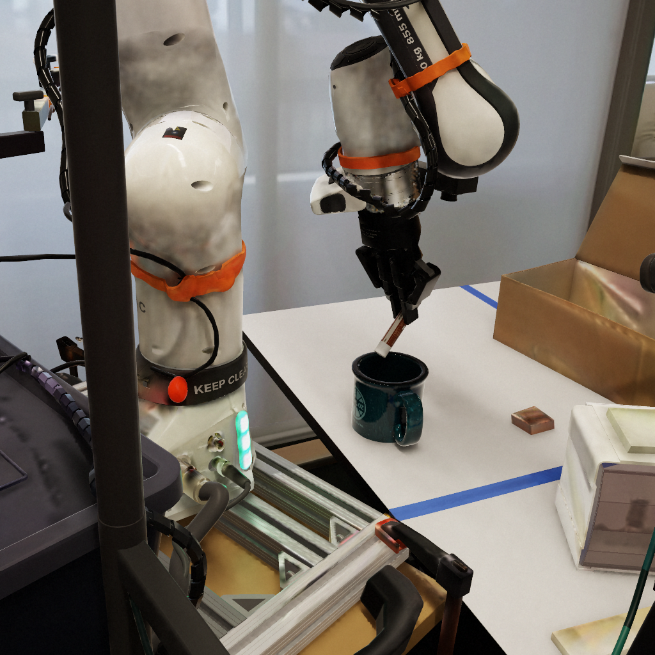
[INFO] est. distance the small brown block seen at x=535, y=416 to the marker seen at x=391, y=336 (mm): 251
[INFO] closest to lens, the point at x=162, y=254 or the dark teal cup seen at x=397, y=409: point at x=162, y=254
[INFO] point-to-point distance the dark teal cup seen at x=397, y=409–the point at x=625, y=281 (mm): 566
